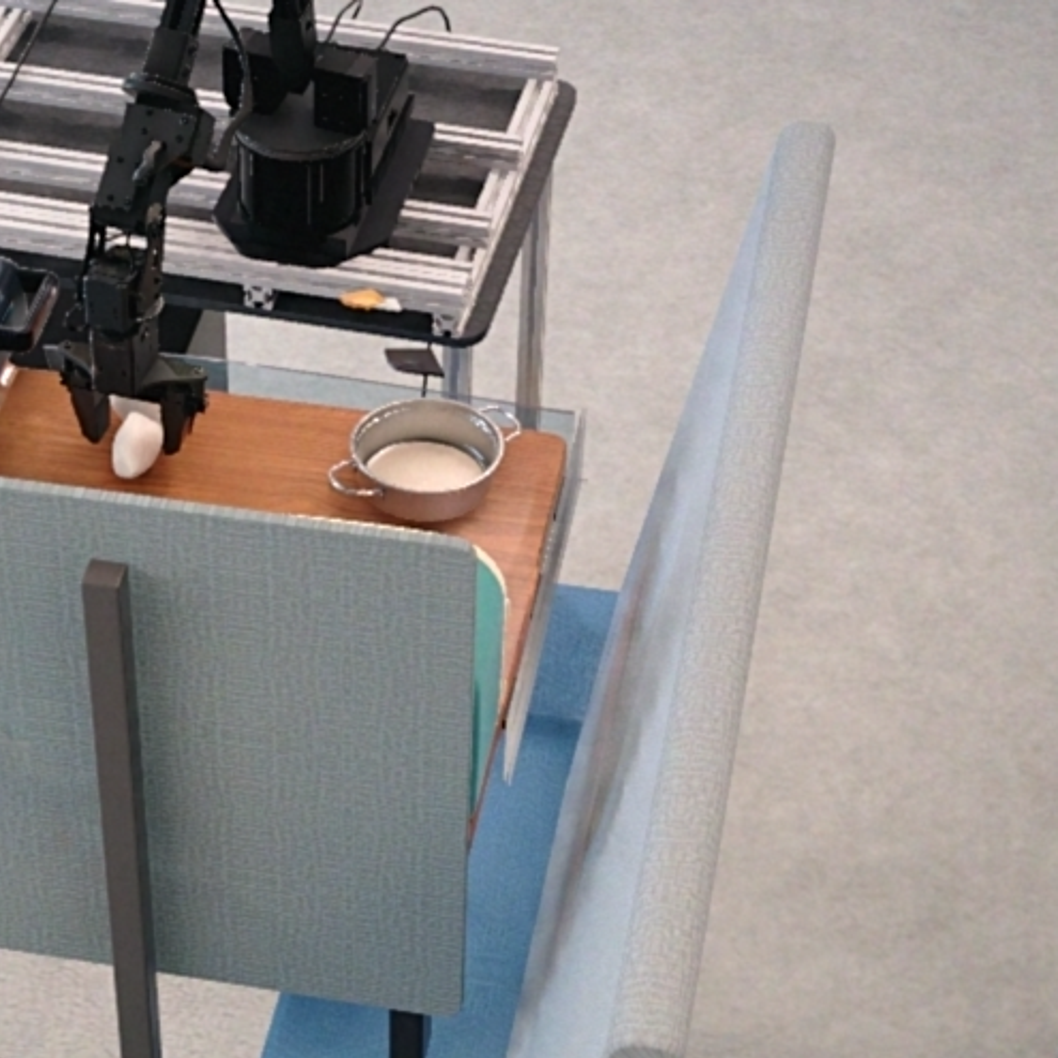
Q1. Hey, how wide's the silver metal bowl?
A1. Somewhere near 0.1 metres.

